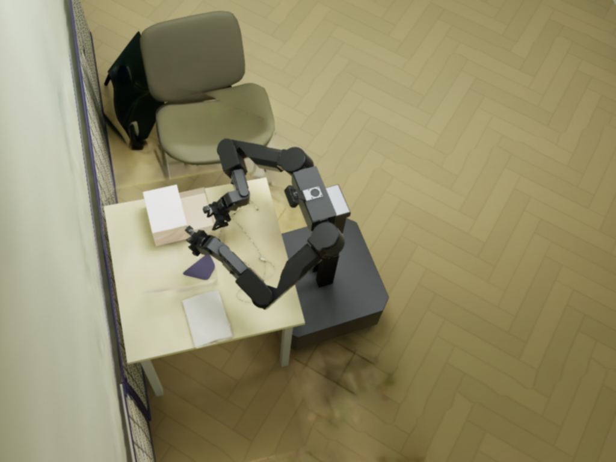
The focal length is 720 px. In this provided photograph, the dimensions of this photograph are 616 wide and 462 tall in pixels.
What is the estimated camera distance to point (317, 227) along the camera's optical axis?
302.8 cm

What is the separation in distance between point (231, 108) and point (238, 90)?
0.141 meters

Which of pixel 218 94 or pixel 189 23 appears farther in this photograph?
pixel 218 94

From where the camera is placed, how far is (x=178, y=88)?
13.344 feet

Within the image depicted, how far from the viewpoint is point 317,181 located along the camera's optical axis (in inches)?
122.75

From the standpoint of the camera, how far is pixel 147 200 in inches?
132.07

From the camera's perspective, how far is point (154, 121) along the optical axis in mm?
4353

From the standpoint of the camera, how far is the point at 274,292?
301.2 cm

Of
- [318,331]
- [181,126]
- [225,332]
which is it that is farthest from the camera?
[181,126]

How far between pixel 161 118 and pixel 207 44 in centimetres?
48.4

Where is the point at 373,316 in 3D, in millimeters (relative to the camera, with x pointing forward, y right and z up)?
(3872, 355, -458)

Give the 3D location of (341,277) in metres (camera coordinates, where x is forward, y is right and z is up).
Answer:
(3.921, 0.182, -0.251)

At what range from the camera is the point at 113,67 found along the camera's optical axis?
4.044 meters

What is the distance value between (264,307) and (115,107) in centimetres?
188.9

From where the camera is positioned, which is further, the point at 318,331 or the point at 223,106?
the point at 223,106

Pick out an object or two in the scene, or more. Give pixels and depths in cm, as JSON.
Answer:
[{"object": "chair", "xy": [199, 104], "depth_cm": 410.9}]

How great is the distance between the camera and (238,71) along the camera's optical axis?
13.553 feet

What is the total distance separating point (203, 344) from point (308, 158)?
950 millimetres
